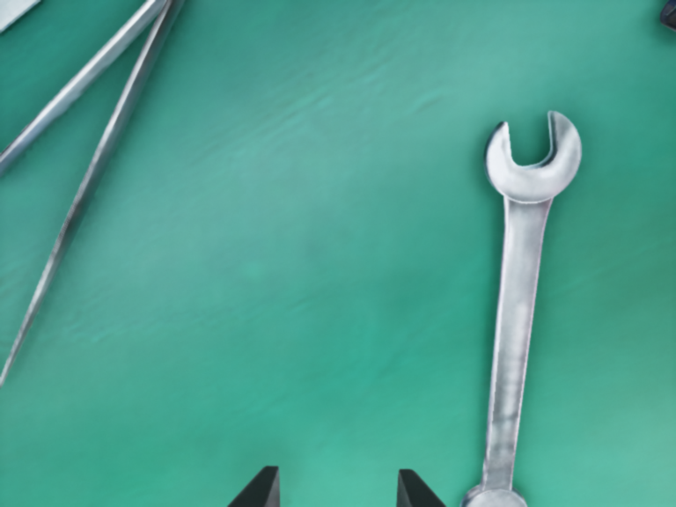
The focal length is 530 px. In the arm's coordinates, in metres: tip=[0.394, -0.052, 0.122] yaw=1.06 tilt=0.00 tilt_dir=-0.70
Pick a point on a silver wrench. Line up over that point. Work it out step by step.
Silver wrench: at (524, 213)
Going straight down, the gripper lands at: (339, 385)
Error right in the picture ≈ 0.044 m
Error up in the picture ≈ 0.051 m
Picture right, in the arm's axes = (cos(yaw), sin(yaw)) = (cos(1.06), sin(1.06)) = (0.489, 0.872)
Picture up, in the arm's axes = (-sin(yaw), cos(yaw)) = (-0.872, 0.489)
Move = error right · picture right + error up · picture up = 0.044 · (0.489, 0.872) + 0.051 · (-0.872, 0.489) = (-0.023, 0.063) m
New position = tip + move = (0.394, -0.052) + (-0.023, 0.063) = (0.371, 0.011) m
Length of the move = √((-0.023)² + 0.063²) = 0.067 m
Lined up before the move (within 0.02 m)? 0.067 ≥ 0.02, so no
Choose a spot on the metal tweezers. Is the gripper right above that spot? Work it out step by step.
Metal tweezers: at (110, 141)
Going straight down, the gripper lands at: (339, 385)
Error right in the picture ≈ -0.054 m
Error up in the picture ≈ 0.067 m
Picture right, in the arm's axes = (cos(yaw), sin(yaw)) = (cos(1.06), sin(1.06)) = (0.489, 0.872)
Picture up, in the arm's axes = (-sin(yaw), cos(yaw)) = (-0.872, 0.489)
Move = error right · picture right + error up · picture up = -0.054 · (0.489, 0.872) + 0.067 · (-0.872, 0.489) = (-0.085, -0.014) m
New position = tip + move = (0.394, -0.052) + (-0.085, -0.014) = (0.309, -0.066) m
Length of the move = √((-0.085)² + (-0.014)²) = 0.086 m
Lined up (within 0.02 m)? 0.086 ≥ 0.02, so no
